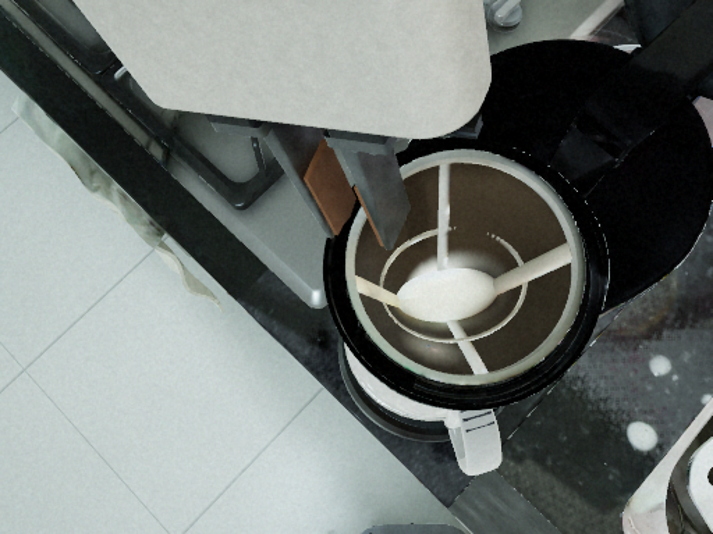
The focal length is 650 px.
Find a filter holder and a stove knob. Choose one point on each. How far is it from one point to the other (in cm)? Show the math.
Filter holder: pixel (478, 259), depth ≈ 41.9 cm
Stove knob: pixel (511, 11), depth ≈ 72.0 cm
Offset in the image plane ≈ 29.5 cm
Depth offset = 72.0 - 41.9 = 30.1 cm
Distance = √(offset in the image plane² + depth offset²) = √(29.5² + 30.1²) = 42.1 cm
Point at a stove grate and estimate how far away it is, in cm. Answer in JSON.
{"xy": [77, 49], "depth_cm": 72.4}
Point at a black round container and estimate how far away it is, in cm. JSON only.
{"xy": [449, 392], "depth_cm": 34.0}
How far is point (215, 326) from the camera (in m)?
1.596
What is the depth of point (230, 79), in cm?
23.2
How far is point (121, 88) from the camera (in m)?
0.711
